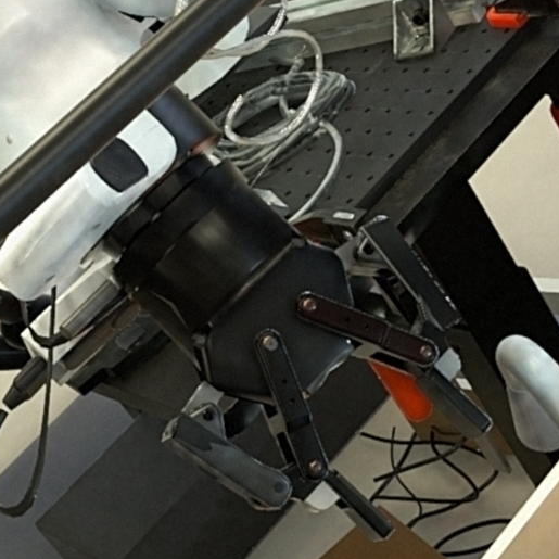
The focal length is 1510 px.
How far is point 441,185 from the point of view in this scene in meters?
1.097

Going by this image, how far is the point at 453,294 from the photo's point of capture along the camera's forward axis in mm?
1231

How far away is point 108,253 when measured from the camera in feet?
2.196

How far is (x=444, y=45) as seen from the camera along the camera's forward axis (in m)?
1.226

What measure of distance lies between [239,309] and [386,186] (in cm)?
47.2

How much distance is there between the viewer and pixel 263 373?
66.0 cm

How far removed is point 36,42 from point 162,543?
4.571 feet

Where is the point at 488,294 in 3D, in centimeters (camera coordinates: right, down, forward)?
(17.4, 1.3, 125.4)

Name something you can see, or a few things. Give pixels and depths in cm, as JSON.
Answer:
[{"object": "grey faucet", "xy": [542, 418], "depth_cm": 82.4}]

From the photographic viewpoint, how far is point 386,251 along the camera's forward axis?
2.237ft

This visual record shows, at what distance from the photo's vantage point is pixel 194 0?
0.530 m

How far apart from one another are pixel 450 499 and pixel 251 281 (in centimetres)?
128.3

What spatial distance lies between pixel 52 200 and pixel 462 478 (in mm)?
1417

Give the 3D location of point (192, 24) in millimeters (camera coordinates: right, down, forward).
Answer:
(-30, -88, 523)

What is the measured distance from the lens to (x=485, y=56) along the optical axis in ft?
3.844
